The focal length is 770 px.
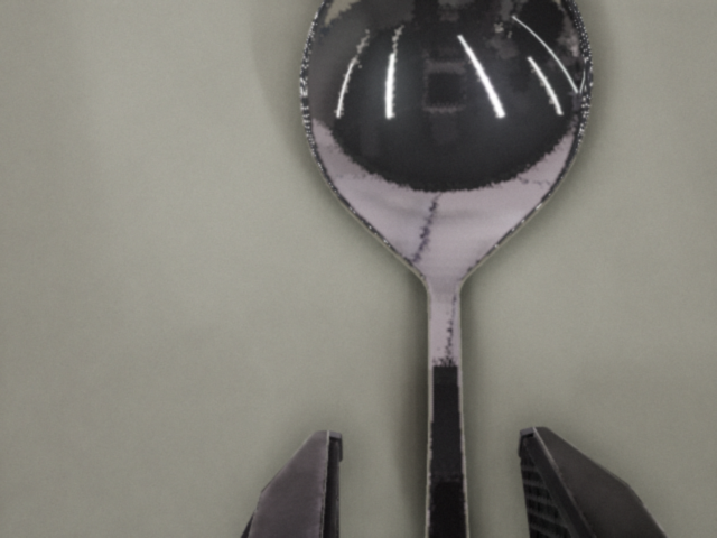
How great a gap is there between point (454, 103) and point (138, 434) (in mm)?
74

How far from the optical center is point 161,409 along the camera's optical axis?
124 millimetres

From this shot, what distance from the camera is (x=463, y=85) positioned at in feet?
0.413

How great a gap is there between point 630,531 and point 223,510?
68 millimetres

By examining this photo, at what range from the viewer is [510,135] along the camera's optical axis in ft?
0.410

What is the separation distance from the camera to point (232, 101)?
5.32 inches

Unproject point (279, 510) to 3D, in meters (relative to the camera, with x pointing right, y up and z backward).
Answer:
(-0.008, -0.024, -0.076)

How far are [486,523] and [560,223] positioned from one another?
1.92 inches

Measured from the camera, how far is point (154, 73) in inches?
5.42

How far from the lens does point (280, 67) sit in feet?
0.446

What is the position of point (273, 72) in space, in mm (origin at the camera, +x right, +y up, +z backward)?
(-15, 35, -136)

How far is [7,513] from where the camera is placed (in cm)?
12.2

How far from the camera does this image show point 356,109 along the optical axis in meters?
0.125

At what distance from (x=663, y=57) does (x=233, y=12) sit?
7.6 centimetres

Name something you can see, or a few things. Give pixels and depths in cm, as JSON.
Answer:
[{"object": "metal spoon", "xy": [420, 104], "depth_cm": 12.7}]
